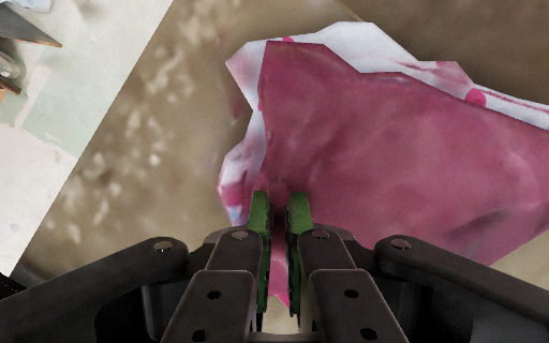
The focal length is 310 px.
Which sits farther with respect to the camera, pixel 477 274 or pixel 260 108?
pixel 260 108

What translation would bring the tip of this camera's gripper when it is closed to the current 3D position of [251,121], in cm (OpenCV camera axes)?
(-1.1, -4.1, 0.8)

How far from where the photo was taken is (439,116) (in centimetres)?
12.5

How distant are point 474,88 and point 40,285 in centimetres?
15.5

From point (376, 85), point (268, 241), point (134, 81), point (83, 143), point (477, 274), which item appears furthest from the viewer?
point (83, 143)

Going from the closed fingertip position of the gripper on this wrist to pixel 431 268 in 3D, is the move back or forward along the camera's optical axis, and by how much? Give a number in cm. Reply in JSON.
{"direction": "back", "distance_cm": 6.2}

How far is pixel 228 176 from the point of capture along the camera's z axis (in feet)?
0.461

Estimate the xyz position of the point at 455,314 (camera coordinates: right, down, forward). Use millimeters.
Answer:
(41, 33, 72)

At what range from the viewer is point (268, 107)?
0.412 feet

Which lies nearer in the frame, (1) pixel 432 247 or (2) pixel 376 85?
(1) pixel 432 247

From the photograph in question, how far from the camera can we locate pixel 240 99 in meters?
0.146

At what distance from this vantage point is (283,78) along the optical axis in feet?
0.405

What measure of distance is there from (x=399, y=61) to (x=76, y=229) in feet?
0.571

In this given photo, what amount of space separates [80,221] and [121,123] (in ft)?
0.186

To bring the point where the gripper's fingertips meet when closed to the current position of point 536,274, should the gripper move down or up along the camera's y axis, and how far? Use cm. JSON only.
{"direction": "down", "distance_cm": 3.7}

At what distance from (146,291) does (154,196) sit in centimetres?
9.1

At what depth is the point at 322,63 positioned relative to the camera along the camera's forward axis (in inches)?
4.81

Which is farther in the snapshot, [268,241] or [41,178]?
[41,178]

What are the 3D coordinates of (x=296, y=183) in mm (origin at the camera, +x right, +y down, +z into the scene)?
(9, 5, 123)

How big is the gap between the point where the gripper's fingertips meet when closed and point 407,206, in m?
0.055

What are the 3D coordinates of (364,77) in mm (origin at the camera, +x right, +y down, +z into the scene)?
(35, -37, 124)

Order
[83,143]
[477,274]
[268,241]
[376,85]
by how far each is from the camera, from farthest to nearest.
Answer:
[83,143]
[376,85]
[268,241]
[477,274]

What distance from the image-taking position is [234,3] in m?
0.136

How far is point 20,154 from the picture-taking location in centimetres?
95.3

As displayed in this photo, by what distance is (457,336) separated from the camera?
0.236ft

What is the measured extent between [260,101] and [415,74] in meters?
0.064

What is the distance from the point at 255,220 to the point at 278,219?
1.5 centimetres
